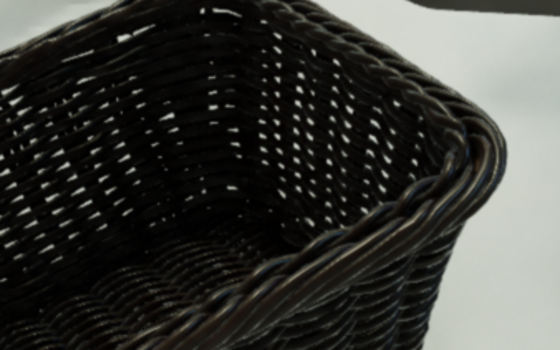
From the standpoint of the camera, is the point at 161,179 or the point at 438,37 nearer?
the point at 161,179

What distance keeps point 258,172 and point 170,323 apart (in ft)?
0.580

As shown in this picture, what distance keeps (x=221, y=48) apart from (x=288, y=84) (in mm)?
37

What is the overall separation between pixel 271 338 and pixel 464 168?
7.3 cm

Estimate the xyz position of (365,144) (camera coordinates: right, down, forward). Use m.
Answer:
(0.029, -0.010, 0.442)

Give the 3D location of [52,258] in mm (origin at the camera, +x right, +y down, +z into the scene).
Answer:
(-86, 32, 509)

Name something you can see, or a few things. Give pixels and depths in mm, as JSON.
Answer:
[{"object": "dark brown woven basket", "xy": [320, 284], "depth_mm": 345}]

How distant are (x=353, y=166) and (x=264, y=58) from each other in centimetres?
6.6

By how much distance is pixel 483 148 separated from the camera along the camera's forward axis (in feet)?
1.232

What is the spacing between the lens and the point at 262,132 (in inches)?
19.93

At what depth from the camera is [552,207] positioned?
51.2cm

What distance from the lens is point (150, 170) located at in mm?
518

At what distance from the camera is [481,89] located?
59.4 cm

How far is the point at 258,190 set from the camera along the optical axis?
51.5cm

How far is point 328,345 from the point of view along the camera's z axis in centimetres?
37.6

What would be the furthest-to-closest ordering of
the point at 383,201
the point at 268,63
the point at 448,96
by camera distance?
the point at 268,63
the point at 383,201
the point at 448,96

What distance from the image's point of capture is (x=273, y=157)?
1.637 feet
